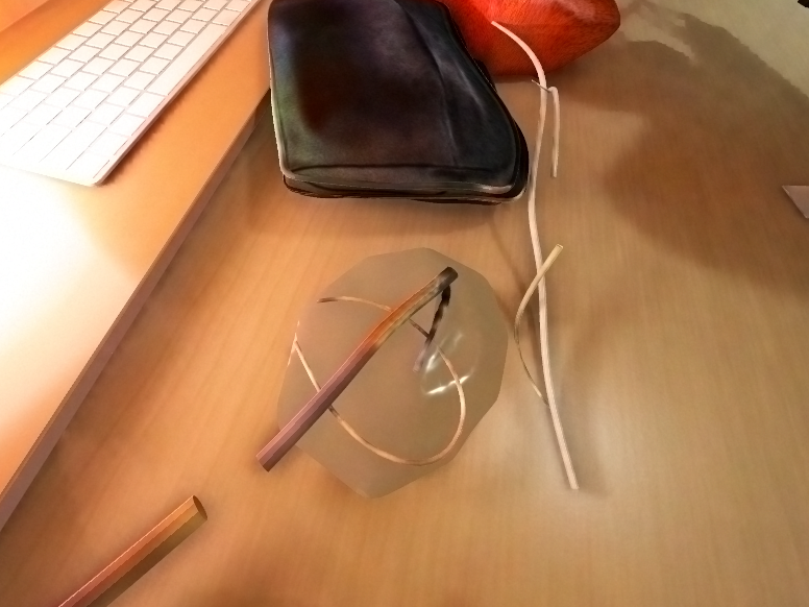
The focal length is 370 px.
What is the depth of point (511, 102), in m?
0.297
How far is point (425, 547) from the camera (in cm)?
14.8
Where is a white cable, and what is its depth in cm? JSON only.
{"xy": [530, 291], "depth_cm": 18.9}
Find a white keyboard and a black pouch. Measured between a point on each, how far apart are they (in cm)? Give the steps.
White keyboard: pixel (43, 128), depth ≈ 23.4 cm
Black pouch: pixel (366, 59), depth ≈ 23.6 cm
Difference across the image ≈ 21.1 cm
Depth difference = 23.6 - 23.4 = 0.2 cm
Distance = sqrt(difference across the image^2 + depth difference^2) = sqrt(21.1^2 + 0.2^2) = 21.1 cm
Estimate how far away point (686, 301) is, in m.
0.207
